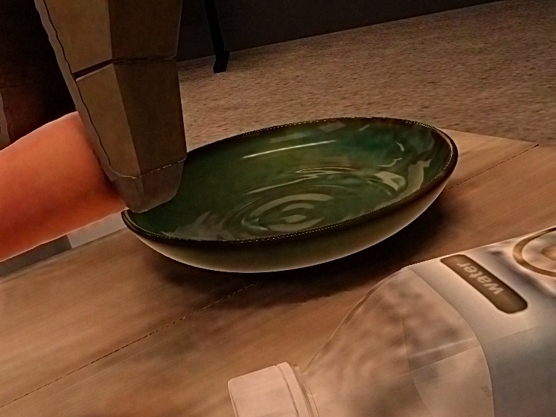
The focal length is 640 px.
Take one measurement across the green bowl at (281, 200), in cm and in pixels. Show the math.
Physical span ≈ 17.5 cm
Edges: (128, 228), (456, 163)
Apparent span = √((456 - 128)² + (228 - 163)²) = 334 px
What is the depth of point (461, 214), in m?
0.372
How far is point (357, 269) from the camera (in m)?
0.334
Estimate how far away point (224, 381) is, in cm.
26.5
